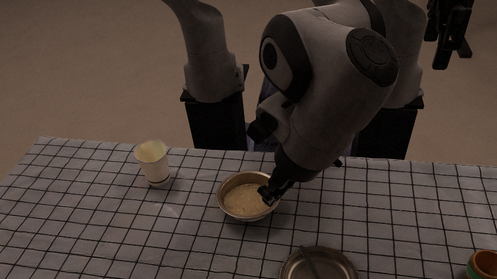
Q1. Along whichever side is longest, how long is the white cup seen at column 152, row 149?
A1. Roughly 4 inches at its longest.

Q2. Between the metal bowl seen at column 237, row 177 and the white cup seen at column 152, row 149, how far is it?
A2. Straight line: 8 inches.

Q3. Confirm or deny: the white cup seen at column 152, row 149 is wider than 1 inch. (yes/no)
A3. Yes

